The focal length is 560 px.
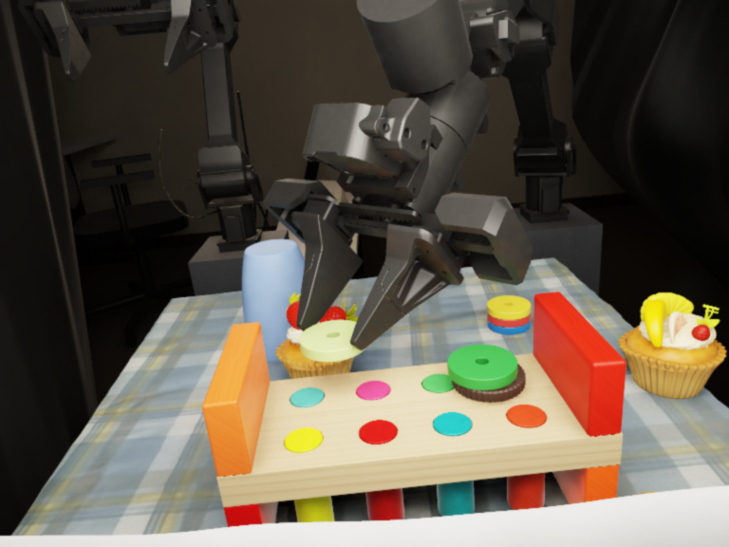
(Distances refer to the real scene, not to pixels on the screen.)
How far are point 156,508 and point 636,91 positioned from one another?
1.180 m

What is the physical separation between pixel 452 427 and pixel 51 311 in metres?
1.186

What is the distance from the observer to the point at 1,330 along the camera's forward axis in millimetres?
1038

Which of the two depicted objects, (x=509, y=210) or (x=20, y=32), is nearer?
(x=509, y=210)

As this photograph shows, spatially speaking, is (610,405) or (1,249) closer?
(610,405)

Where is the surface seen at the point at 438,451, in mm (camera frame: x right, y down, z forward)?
(39, 95, 302)

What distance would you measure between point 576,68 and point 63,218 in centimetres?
136.6

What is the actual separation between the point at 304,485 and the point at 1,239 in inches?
40.71

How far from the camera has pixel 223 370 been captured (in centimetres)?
31.3

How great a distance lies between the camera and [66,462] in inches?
16.95

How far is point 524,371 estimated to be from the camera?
36.7 centimetres

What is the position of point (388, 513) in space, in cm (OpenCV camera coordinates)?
(1.4, 14.0, 33.0)

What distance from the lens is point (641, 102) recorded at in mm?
1079

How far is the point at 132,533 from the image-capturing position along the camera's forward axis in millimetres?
356

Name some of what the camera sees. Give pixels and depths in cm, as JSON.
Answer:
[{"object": "stacked rings", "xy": [523, 309], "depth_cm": 55.1}, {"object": "cupcake", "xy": [687, 354], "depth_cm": 41.4}, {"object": "dark round disc", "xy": [509, 388], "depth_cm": 33.6}, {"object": "wooden bench", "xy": [253, 425], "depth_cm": 31.7}]

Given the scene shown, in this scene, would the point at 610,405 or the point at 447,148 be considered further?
the point at 447,148

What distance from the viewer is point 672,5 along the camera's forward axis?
100.9cm

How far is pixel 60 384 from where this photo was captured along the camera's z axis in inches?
50.27
